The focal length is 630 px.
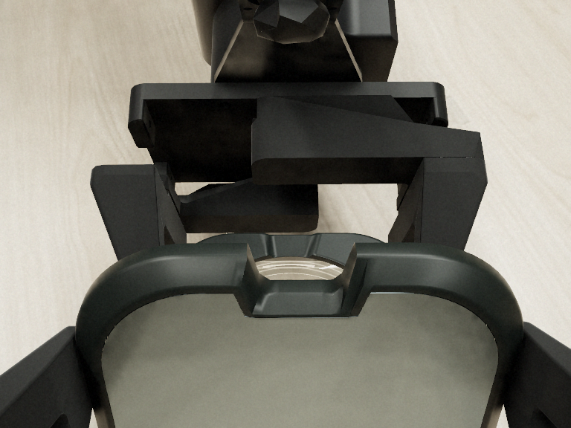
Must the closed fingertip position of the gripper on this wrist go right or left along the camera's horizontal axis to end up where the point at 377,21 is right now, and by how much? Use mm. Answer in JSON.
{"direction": "right", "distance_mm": 29}

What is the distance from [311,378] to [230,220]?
0.457 feet

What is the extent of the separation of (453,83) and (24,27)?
0.251m

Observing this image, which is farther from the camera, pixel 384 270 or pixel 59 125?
pixel 59 125

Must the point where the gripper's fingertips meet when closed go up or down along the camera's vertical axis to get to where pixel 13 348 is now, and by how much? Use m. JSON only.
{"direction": "down", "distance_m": 0.030}

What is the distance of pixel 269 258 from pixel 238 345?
89 mm

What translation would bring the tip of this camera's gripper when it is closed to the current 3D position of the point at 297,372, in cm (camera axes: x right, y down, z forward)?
(0.0, 0.2, -1.0)

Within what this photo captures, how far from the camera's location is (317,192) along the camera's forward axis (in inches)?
9.34

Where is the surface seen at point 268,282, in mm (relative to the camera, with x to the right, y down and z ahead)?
(-3, 11, 99)

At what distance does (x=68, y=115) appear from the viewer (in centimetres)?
33.0

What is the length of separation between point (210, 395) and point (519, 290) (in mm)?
201

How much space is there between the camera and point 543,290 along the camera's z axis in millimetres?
271

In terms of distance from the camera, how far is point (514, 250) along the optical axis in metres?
0.283

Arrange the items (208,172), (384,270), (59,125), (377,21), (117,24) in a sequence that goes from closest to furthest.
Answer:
(384,270) → (377,21) → (208,172) → (59,125) → (117,24)

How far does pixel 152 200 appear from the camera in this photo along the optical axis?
0.611ft

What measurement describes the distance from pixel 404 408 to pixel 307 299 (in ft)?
0.094

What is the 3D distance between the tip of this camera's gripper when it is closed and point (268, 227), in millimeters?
136

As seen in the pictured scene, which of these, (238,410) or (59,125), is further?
(59,125)

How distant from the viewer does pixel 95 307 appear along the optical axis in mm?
96

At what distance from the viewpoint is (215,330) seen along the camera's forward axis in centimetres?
9.7

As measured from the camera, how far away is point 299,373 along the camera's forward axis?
102mm

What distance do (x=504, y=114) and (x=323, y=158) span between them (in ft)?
0.594

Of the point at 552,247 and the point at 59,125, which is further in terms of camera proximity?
the point at 59,125

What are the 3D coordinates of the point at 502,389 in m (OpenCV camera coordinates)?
(0.037, 0.030, 0.107)

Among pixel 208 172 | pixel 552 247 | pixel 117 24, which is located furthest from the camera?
pixel 117 24

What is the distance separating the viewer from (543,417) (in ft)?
0.329

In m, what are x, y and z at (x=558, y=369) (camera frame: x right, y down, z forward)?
(0.039, 0.022, 0.090)
